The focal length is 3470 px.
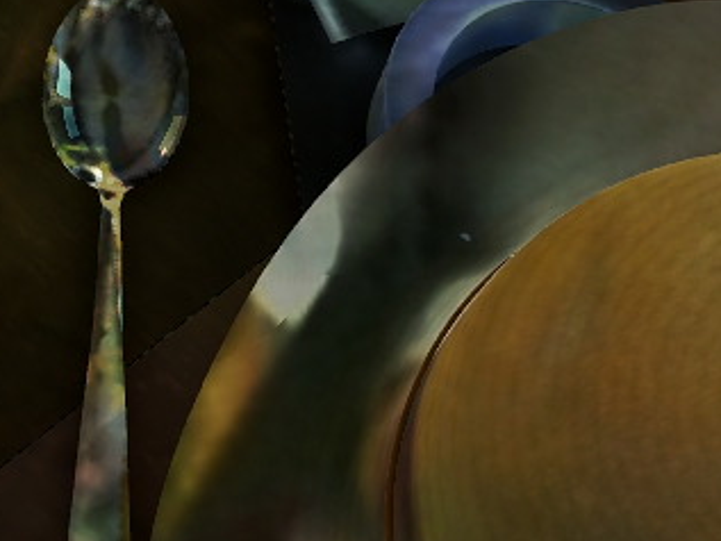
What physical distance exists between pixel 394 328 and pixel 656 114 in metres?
0.099

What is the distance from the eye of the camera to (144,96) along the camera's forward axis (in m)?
1.014

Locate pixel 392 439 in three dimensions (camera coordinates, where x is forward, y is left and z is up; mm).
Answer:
(909, -8, -44)

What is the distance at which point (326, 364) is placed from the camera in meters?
0.942

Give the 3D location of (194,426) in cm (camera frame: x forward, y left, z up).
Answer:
(91.9, 4.4, -4.1)

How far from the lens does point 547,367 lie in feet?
2.807

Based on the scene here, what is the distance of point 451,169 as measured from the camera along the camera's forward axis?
95.8cm

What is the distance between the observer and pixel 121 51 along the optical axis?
3.333 ft

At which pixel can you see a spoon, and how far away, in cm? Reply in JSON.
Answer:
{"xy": [123, 101], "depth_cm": 101.4}

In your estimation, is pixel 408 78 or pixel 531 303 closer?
pixel 531 303

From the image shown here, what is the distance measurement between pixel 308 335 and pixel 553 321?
10.0 cm

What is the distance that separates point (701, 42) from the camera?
96.7cm

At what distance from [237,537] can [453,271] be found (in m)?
0.096

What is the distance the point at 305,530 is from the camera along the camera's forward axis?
3.038ft

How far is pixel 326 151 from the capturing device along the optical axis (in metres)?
0.992

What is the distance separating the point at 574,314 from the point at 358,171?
0.103 m
